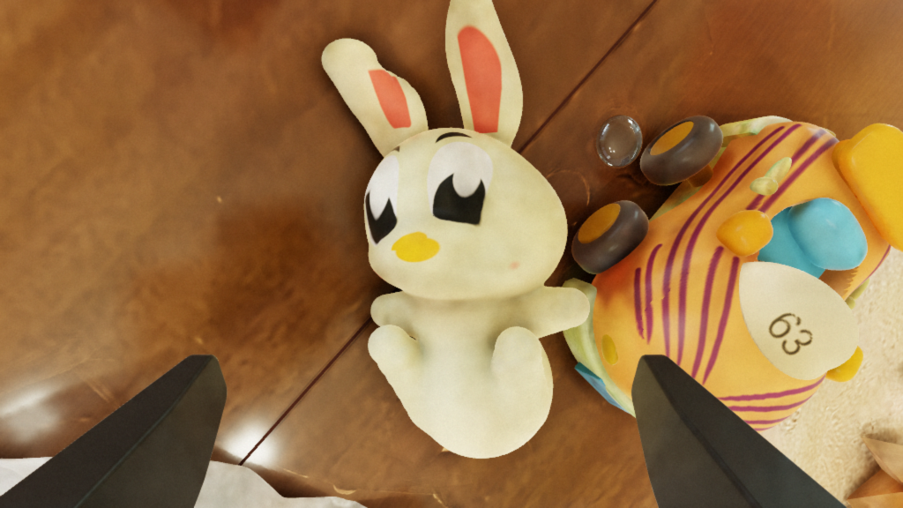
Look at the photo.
<question>does the bunny toy at (489, 397) fall within 10 centimeters of gripper tips
(a) No
(b) Yes</question>
<answer>b</answer>
<question>How far ahead of your fingertips is the spot at pixel (422, 87), counting only the way the gripper faces?
(a) 5.5 centimeters
(b) 11.3 centimeters
(c) 7.9 centimeters</question>
<answer>b</answer>
<question>Teleop check — nudging the hand 3 centimeters forward, would it still be short of the spot at pixel (630, 297)?
(a) No
(b) Yes</question>
<answer>b</answer>
<question>To get my fingers lined up with the spot at pixel (422, 87), which way and how far do I move sideways, in centimeters?</question>
<answer>0.6 centimeters to the left</answer>
<question>Left of the end effector or right of it, where's the spot at pixel (53, 47)?
(a) left
(b) right</question>
<answer>a</answer>
<question>What distance separates the spot at pixel (53, 47) from the camera?
(a) 21.0 centimeters
(b) 14.7 centimeters</question>
<answer>b</answer>
